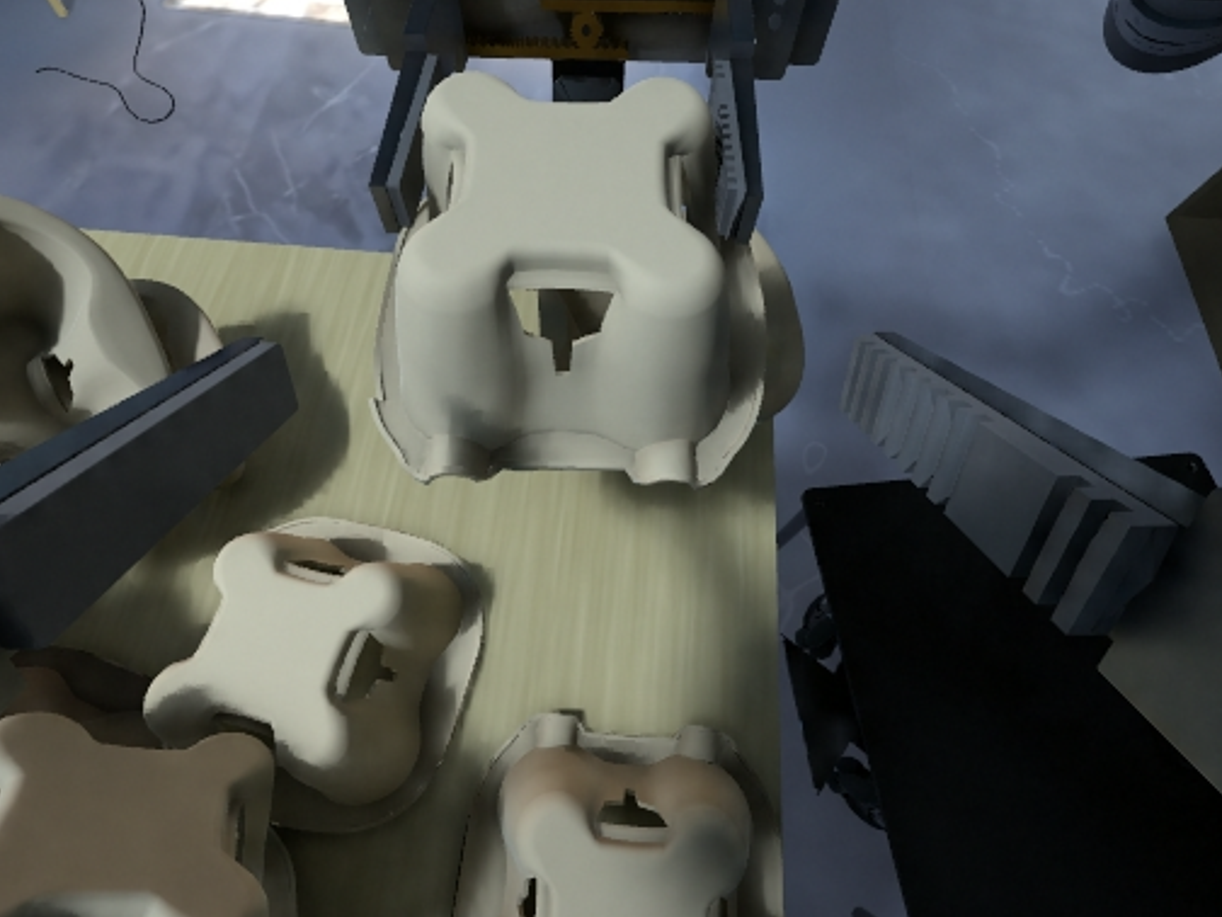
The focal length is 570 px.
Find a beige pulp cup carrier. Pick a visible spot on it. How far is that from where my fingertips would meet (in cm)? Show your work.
Where the fingertips would meet: pixel (571, 371), depth: about 9.4 cm
Beige pulp cup carrier: pixel (614, 884), depth: about 15.3 cm
Forward = object depth - fingertip depth = 15.3 - 9.4 = 5.9 cm
Right of the fingertips: about 1.0 cm
Down from the fingertips: about 12.6 cm
Distance = sqrt(forward^2 + right^2 + down^2) = sqrt(5.9^2 + 1.0^2 + 12.6^2) = 13.9 cm
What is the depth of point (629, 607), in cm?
22.8
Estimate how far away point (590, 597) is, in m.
0.23
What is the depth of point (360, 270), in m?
0.29
